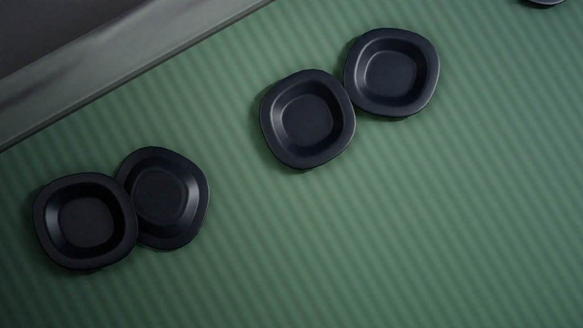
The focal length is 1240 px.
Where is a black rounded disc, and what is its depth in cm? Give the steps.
Location: (290, 127)
Opposite edges: (286, 76), (328, 161)
Apparent size = sqrt((328 - 286)**2 + (161 - 76)**2) = 95 px
True size ~ 6.3 cm
Distance = focal length * true size / apparent size = 1240 * 6.3 / 95 = 82.2 cm
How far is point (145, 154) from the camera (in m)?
0.792
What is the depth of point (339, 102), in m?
0.810
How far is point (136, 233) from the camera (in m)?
0.772
